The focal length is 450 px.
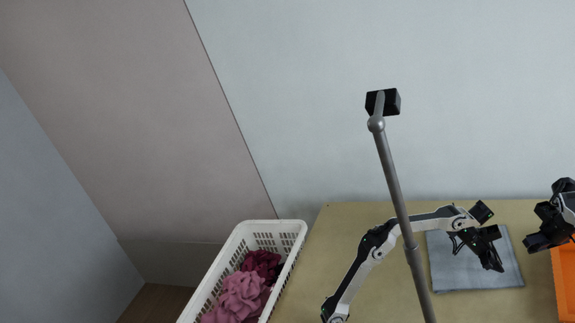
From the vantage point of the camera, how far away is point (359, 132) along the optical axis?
6.333 feet

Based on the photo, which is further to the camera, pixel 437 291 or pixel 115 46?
pixel 115 46

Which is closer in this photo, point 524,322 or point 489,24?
point 524,322

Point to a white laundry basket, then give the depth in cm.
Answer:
(207,286), 181.1 cm

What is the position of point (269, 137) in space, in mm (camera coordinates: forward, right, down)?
(2128, -83, -112)

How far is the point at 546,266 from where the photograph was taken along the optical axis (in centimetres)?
141.8

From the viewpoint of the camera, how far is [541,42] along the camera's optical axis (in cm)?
147.0

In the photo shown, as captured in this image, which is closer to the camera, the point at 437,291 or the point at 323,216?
the point at 437,291

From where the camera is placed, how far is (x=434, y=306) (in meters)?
1.426

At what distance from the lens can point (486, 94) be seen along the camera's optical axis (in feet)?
5.363

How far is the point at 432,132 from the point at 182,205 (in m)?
1.537

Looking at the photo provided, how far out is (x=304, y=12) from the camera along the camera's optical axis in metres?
1.703

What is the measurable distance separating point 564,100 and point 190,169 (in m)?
1.751

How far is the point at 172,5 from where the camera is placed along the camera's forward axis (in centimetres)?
189.6

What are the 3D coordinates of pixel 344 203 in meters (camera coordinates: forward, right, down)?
(2.012, 0.253, 0.185)

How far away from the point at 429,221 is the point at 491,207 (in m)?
0.537

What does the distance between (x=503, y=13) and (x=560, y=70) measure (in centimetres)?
27.3

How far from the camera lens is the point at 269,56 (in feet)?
6.140
